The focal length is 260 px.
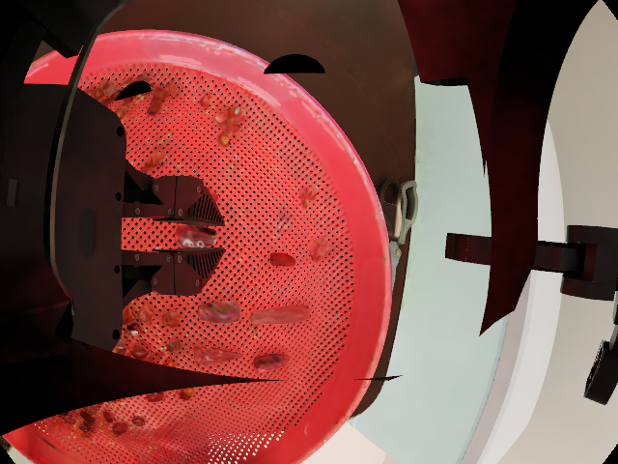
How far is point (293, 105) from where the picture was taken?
9.56 inches

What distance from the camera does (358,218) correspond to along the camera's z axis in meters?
0.284

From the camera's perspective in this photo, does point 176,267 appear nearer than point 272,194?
Yes

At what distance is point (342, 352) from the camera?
0.290 m

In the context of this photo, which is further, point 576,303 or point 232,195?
point 576,303

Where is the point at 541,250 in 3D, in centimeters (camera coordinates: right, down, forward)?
(18.8, 1.5, 14.8)

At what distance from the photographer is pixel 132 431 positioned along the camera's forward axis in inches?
7.07

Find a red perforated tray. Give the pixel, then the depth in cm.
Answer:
(369, 341), 27.3 cm

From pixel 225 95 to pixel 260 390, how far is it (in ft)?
1.113

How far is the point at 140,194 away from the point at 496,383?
725 mm

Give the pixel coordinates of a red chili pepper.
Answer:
[217,354]

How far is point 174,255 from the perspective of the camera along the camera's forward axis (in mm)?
130

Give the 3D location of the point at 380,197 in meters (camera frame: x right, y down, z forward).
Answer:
(0.098, -0.047, 0.340)

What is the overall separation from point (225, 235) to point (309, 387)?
21.0cm

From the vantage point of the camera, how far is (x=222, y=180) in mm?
249

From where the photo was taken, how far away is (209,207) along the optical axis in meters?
0.175

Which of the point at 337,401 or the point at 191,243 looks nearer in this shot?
the point at 191,243

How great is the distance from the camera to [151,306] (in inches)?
8.23

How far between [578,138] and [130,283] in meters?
1.685
